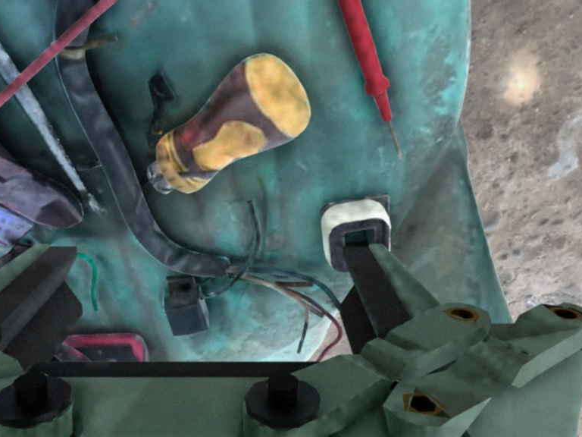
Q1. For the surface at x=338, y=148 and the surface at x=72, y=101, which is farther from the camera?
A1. The surface at x=338, y=148, by depth.

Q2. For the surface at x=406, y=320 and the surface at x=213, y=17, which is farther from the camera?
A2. The surface at x=213, y=17, by depth.

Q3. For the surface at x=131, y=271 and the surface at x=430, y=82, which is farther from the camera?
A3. The surface at x=131, y=271, by depth.

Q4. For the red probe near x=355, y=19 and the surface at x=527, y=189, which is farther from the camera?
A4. The surface at x=527, y=189, by depth.

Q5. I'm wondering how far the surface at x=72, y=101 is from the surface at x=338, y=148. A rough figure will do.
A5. Looks like 11 centimeters.

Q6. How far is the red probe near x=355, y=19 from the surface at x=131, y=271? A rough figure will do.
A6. I get 16 centimeters.

